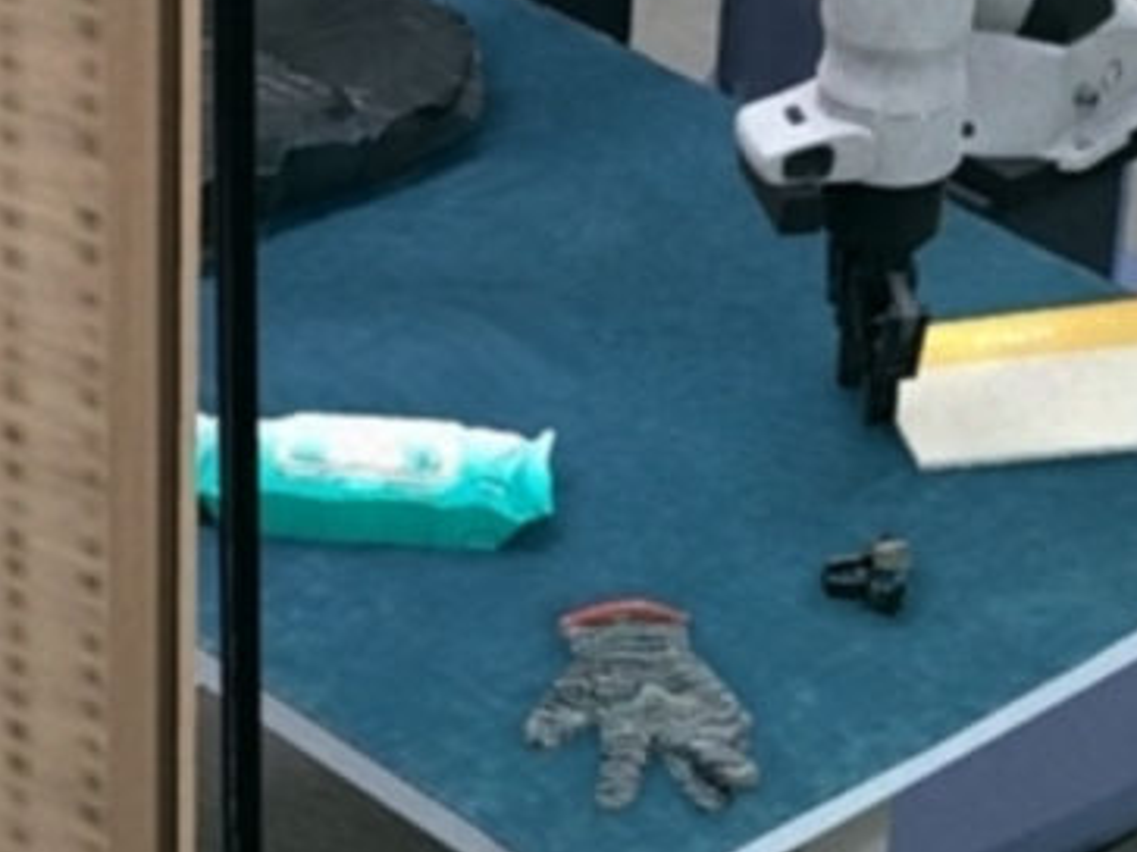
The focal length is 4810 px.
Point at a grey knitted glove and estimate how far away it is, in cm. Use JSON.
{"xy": [662, 690], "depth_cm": 263.4}
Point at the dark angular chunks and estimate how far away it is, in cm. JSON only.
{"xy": [875, 577], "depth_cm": 274.3}
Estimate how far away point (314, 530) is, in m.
2.78
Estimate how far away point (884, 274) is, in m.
2.86
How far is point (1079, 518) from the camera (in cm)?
284.2
